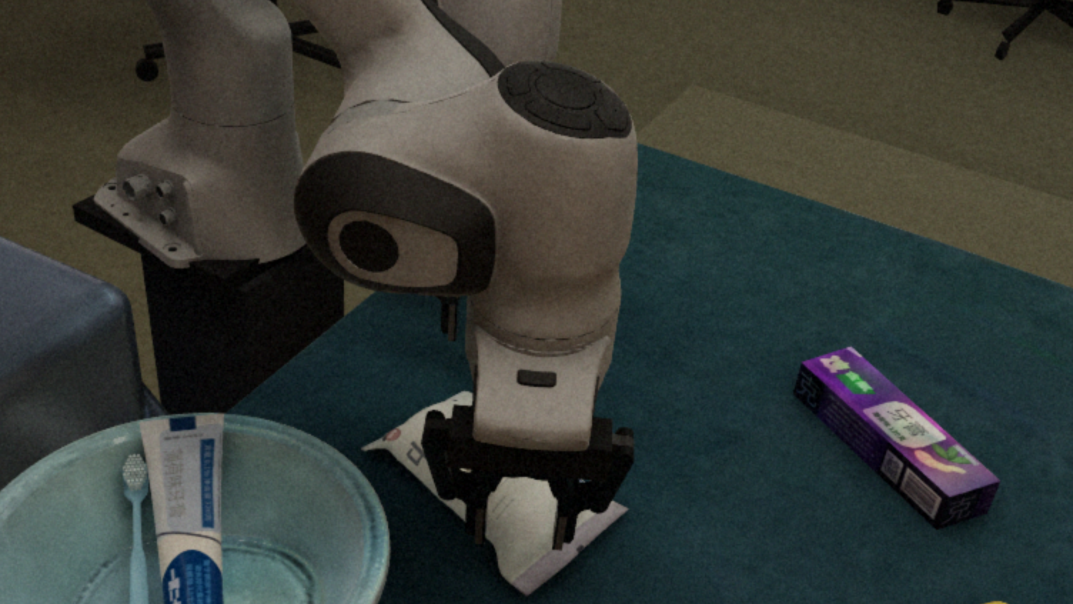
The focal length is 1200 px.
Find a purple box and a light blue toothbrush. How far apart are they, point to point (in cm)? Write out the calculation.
Purple box: pixel (936, 481), depth: about 96.4 cm
Light blue toothbrush: pixel (137, 597), depth: about 78.7 cm
Offset across the image: about 57.7 cm
Depth offset = 96.4 - 78.7 = 17.7 cm
Straight-line distance = sqrt(offset across the image^2 + depth offset^2) = sqrt(57.7^2 + 17.7^2) = 60.4 cm
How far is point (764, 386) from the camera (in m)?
1.102
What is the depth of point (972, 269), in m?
1.310
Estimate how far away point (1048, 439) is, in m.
1.085
